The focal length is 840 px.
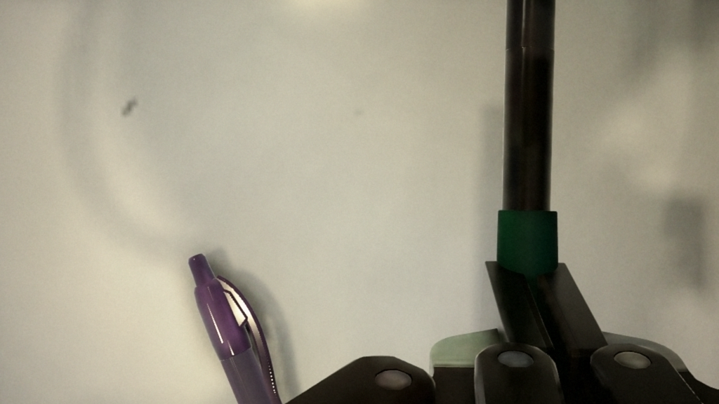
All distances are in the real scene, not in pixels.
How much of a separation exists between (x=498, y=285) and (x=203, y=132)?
13.8 cm

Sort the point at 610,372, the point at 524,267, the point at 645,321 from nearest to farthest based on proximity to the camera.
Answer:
1. the point at 610,372
2. the point at 524,267
3. the point at 645,321

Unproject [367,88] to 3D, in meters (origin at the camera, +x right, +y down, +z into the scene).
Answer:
(0.003, -0.036, 0.264)

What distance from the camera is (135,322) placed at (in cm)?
25.9

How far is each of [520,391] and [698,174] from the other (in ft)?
0.57

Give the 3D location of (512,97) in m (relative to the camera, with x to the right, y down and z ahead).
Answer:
(0.029, -0.020, 0.161)

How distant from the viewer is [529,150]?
0.16m

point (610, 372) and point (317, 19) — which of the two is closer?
point (610, 372)

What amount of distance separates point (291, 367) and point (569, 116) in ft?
0.38

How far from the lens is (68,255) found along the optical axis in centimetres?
26.1

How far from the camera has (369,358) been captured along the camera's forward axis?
0.12 m

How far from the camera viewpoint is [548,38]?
16.1 cm

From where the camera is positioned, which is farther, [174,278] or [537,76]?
[174,278]

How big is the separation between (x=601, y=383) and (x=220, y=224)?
16.3 centimetres

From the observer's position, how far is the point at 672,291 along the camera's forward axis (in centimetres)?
25.9

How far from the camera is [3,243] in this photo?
0.26 metres

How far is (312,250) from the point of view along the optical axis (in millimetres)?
260
